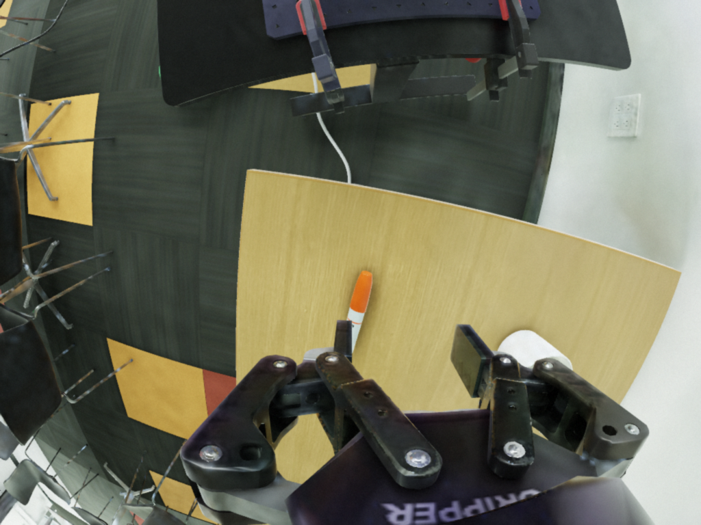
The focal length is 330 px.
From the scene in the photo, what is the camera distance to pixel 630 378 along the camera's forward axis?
45.5cm

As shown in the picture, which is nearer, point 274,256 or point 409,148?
point 274,256

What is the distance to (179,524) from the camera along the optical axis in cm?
119.8

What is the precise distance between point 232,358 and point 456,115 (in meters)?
1.34

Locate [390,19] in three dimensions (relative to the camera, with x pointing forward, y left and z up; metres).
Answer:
(0.268, -0.041, 0.250)

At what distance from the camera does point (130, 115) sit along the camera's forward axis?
102.8 cm

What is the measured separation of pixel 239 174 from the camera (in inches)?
43.26

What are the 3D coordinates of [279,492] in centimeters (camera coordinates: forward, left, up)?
(6.4, 1.7, -5.6)

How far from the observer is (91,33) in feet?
2.93

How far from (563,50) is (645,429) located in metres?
0.39

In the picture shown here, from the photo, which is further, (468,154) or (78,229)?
(78,229)

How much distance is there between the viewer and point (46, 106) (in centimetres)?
99.4

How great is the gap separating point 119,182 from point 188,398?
111.0 cm

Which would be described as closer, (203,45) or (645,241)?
(203,45)

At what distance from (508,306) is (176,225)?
120.0 cm

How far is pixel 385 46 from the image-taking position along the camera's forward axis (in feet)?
0.92

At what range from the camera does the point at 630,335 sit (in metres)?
0.42

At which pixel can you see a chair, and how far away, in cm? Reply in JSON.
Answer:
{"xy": [26, 393], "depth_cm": 71.1}
